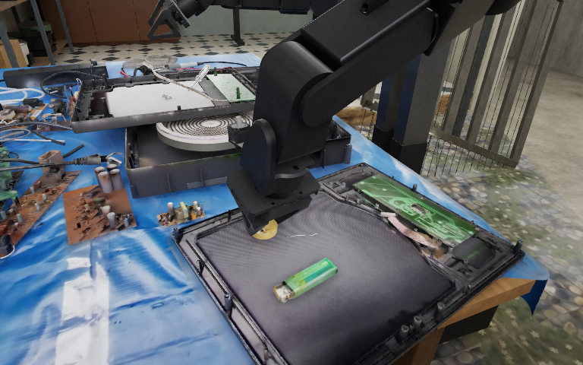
i need the depth for the small brown circuit board at pixel (x=185, y=214)
(Unit: cm) Number only. -> 54.6
i need the depth for the green circuit board at pixel (x=229, y=89)
(Unit: cm) Number only. -> 82.0
i need the depth for the point at (x=143, y=87)
(Unit: cm) Number only. -> 86.4
i need the depth for the point at (x=39, y=119)
(Unit: cm) Number only. -> 86.5
i need the depth for the point at (x=392, y=61)
(Unit: cm) Number only. -> 33.6
i need the depth for the green lighter at pixel (x=312, y=277)
(Unit: cm) Number only. -> 43.6
Find the real distance, not the image one, between the green lighter at pixel (x=312, y=277) and the small brown circuit board at pixel (x=185, y=214). (Unit: cm) Number only. -> 22.6
Give me the range from the camera to the point at (x=155, y=195). (Unit: cm) Number only. -> 58.9
